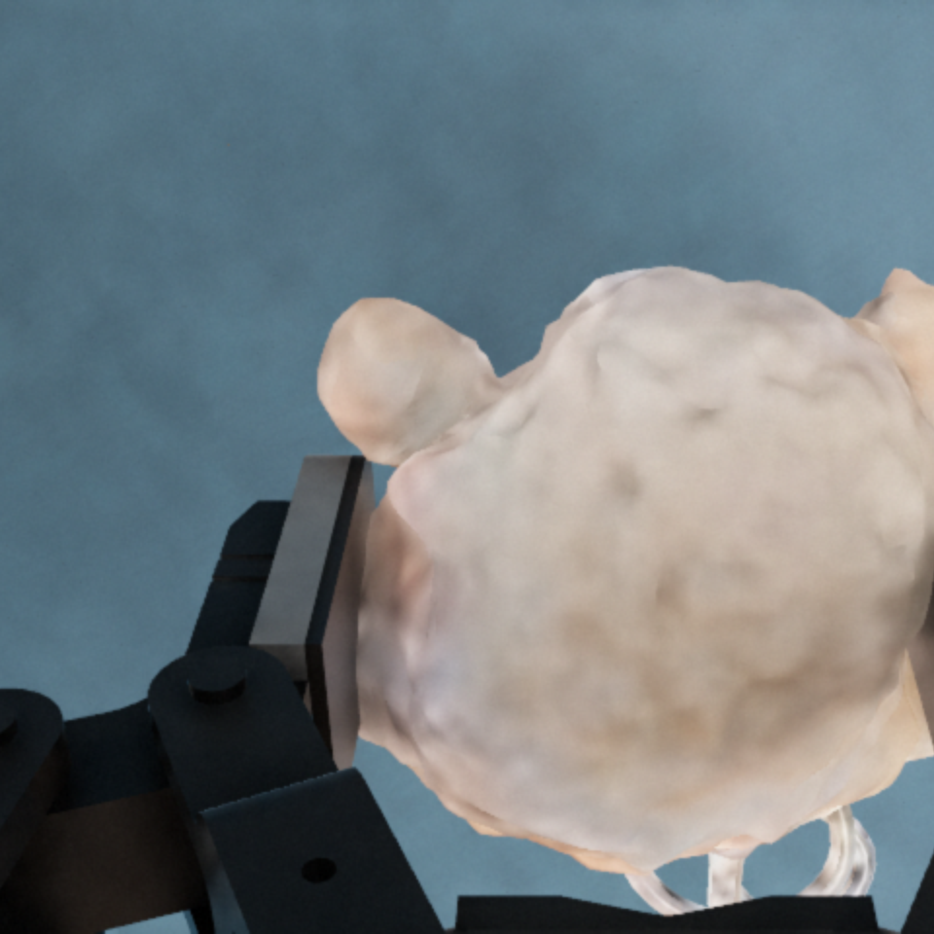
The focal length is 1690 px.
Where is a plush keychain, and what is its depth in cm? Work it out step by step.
Location: (674, 565)
Endpoints: (361, 587), (931, 592)
Span in pixels = sqrt((931 - 361)^2 + (592 - 587)^2) = 570 px
Real span: about 5.8 cm
Depth = focal length * real span / span in pixels = 1690 * 5.8 / 570 = 17.2 cm
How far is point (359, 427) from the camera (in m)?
0.177
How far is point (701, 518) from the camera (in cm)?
15.8
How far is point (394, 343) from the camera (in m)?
0.174
